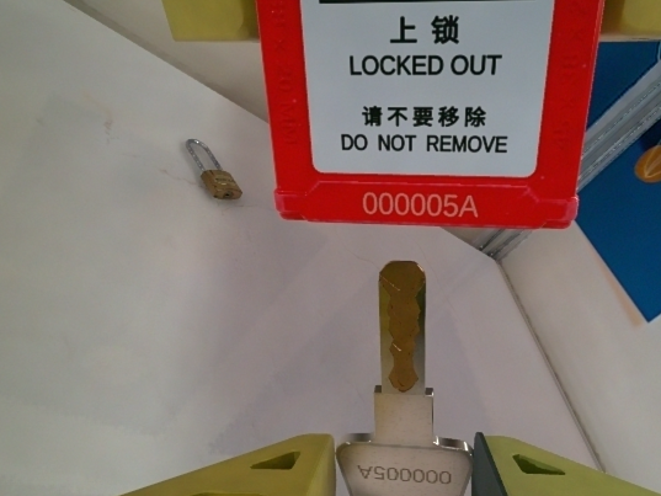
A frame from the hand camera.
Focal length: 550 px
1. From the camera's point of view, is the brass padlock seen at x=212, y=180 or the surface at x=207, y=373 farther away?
The farther one is the brass padlock seen at x=212, y=180.
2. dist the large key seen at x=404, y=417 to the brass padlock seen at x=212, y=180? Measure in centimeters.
About 43.6 cm, straight-line.
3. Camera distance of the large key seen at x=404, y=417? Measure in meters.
The camera is 0.087 m from the large key seen at x=404, y=417.
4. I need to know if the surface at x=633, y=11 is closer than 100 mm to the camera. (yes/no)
Yes.
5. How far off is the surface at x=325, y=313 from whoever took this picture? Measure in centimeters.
Approximately 48.0 cm.
